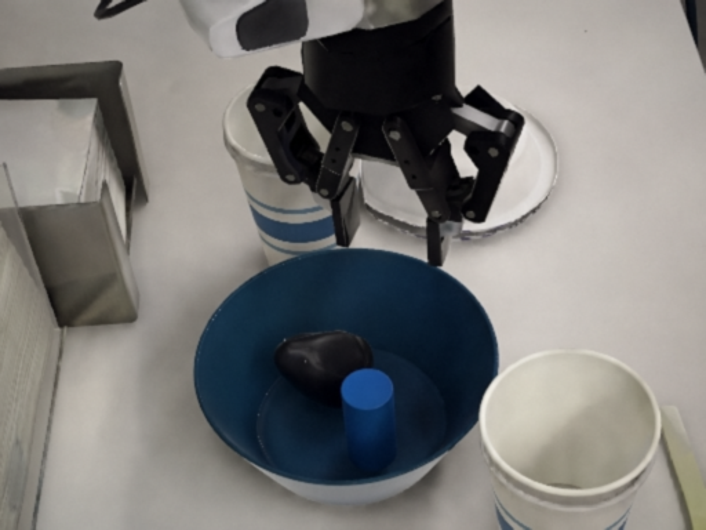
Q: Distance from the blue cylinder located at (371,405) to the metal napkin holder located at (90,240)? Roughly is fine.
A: 0.21 m
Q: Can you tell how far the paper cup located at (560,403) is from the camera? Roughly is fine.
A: 0.71 m
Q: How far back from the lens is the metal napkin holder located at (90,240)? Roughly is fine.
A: 0.83 m
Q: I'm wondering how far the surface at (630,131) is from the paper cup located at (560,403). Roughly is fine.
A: 0.34 m
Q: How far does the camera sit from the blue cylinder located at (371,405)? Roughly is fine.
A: 0.75 m
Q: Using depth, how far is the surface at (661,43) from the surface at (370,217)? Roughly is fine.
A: 0.29 m
